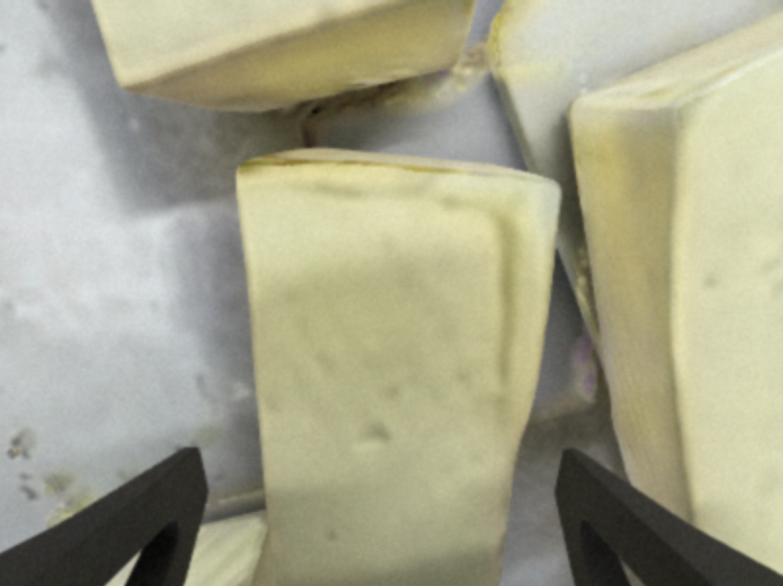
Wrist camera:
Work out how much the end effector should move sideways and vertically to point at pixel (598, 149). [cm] right: 4.8 cm, up: 6.4 cm
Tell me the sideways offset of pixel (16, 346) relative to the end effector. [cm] left: 12.0 cm
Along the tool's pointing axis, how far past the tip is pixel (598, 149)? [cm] 2.8 cm
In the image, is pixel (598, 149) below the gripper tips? no
